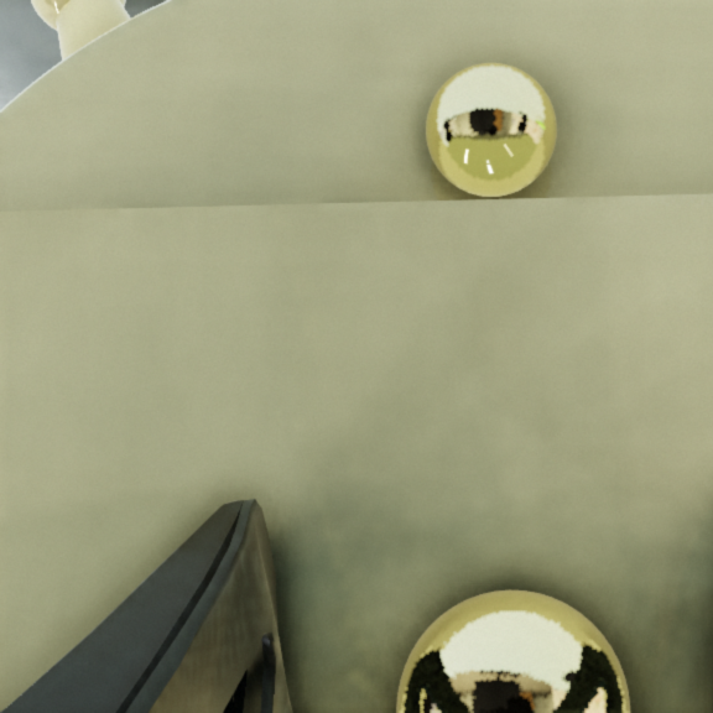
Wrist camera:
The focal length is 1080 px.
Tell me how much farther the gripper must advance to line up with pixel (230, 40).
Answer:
Roughly 4.3 inches.
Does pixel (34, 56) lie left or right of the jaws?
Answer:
Pretty sure it's left.
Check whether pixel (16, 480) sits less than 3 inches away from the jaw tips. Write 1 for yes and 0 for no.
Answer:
1
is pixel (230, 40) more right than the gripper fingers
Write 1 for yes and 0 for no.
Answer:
0
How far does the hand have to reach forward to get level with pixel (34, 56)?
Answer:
Looks like 6.6 inches.
